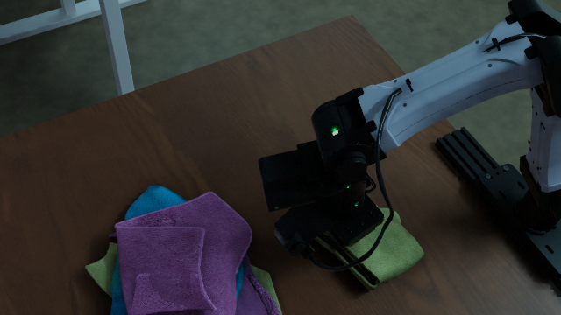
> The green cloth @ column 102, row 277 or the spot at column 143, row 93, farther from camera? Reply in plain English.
The spot at column 143, row 93, I'd say.
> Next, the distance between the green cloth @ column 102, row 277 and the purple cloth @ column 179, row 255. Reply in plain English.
123 mm or so.
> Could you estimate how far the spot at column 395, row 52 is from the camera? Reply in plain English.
Roughly 2291 mm from the viewpoint.
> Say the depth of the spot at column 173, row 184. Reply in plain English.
It's about 1009 mm away.
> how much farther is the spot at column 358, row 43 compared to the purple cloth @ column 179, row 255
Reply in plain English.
Around 392 mm, I think.
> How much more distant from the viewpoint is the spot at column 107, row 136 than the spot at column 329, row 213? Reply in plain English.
The spot at column 107, row 136 is 249 mm farther back.
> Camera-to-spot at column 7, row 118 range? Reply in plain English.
Roughly 1983 mm.
